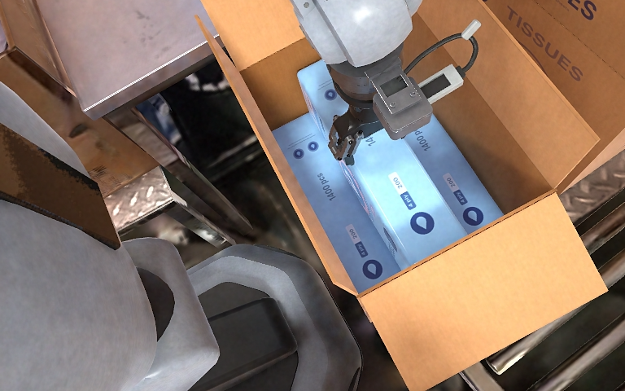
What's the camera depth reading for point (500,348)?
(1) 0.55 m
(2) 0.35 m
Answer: 1
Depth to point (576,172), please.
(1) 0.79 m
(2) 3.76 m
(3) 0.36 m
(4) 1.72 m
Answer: 1
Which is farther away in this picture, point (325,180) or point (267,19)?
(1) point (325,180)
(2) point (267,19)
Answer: 1
